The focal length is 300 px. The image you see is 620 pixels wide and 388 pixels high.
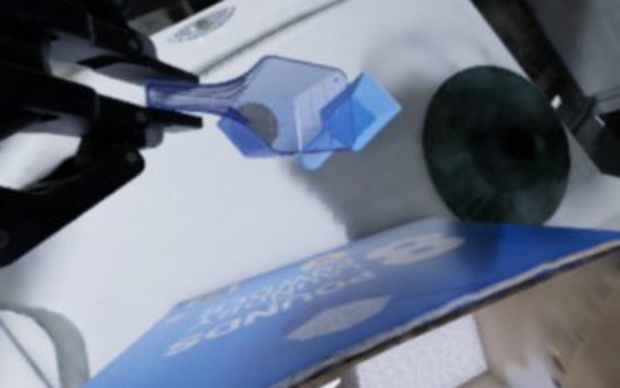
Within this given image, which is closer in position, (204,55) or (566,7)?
(204,55)

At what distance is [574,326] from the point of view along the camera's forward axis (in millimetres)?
183

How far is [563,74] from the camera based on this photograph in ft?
4.29

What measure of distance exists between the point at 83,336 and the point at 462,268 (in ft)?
1.11

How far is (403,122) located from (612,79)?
156.1 cm

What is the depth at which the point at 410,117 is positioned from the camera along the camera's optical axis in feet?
1.20

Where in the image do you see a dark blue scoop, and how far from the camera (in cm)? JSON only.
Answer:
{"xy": [296, 109], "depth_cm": 27.5}

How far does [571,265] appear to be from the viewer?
122mm

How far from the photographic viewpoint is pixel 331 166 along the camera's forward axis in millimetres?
358

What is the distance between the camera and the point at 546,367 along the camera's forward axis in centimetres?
22.2

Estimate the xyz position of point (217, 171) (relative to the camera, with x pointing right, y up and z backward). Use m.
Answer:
(-0.086, 0.030, -0.350)

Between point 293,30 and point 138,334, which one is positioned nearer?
point 138,334

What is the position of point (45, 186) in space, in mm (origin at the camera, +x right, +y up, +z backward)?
(-85, 6, -127)

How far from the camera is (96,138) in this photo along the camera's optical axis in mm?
144

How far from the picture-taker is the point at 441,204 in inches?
14.43

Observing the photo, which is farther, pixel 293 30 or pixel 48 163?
pixel 293 30

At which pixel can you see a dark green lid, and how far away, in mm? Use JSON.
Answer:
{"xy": [489, 115], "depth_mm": 361}

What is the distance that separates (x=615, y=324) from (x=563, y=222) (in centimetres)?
29.8

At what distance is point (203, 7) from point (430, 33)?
531 mm
